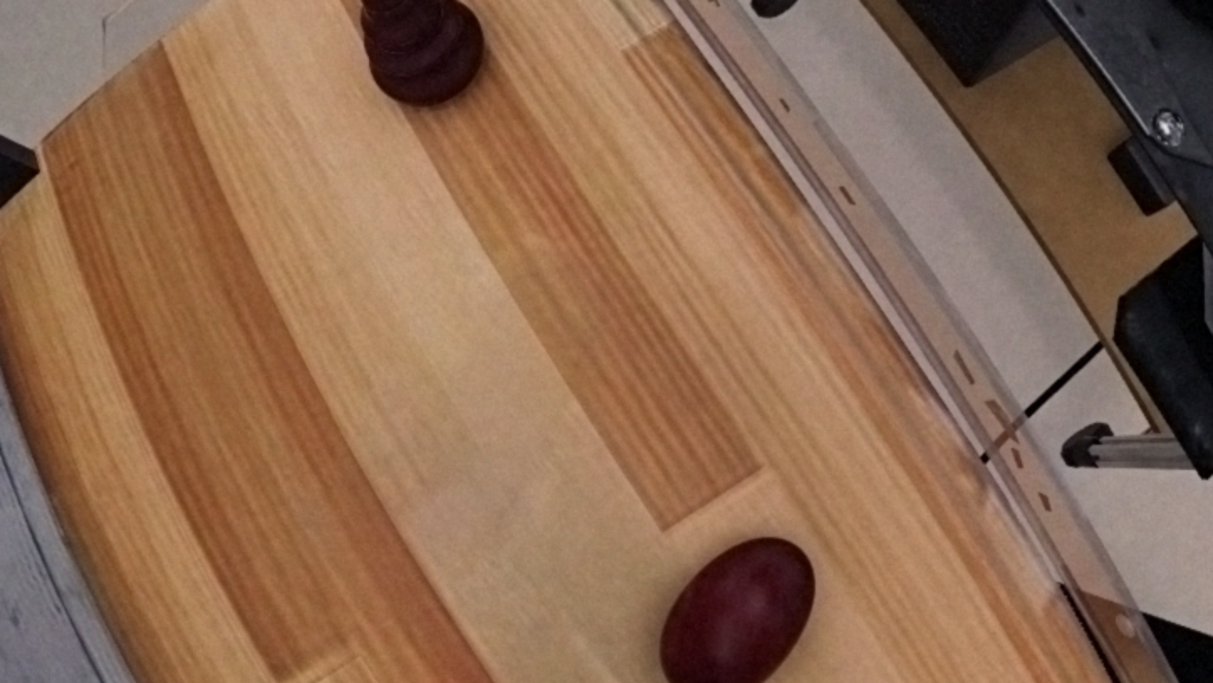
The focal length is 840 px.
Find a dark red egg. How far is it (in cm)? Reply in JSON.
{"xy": [735, 631], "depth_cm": 19.4}
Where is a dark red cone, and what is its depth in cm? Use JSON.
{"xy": [425, 26], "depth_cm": 19.2}
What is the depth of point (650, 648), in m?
0.21
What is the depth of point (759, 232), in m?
0.22
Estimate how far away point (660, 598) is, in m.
0.21
